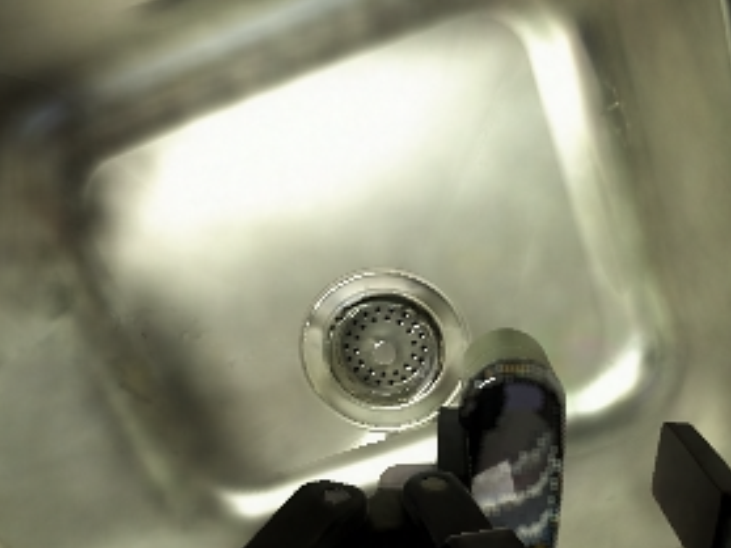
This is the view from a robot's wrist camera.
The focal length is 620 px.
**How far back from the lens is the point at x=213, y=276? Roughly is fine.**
17 inches

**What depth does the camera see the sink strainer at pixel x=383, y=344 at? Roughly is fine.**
18 inches

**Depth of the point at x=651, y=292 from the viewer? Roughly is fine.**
15 inches

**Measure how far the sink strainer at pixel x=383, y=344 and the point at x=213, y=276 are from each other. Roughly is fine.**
5 inches

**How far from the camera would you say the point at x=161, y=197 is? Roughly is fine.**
17 inches

